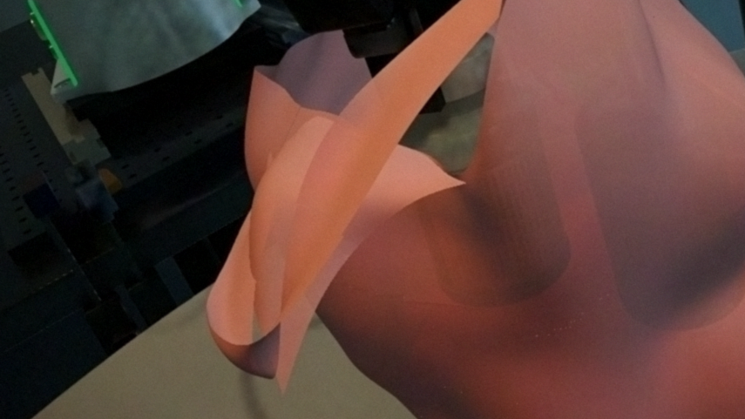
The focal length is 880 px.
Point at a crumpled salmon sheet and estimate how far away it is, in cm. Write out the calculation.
Position in the image: (517, 289)
Opposite edges: (277, 378), (738, 67)
Apparent size = √((738 - 277)² + (378 - 67)²) = 556 px
Real size ≈ 14.5 cm
Distance from the camera = focal length × real size / apparent size = 880 × 14.5 / 556 = 22.9 cm
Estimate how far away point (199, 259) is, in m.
1.46
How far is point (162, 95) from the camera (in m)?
0.72
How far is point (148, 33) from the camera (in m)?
0.68
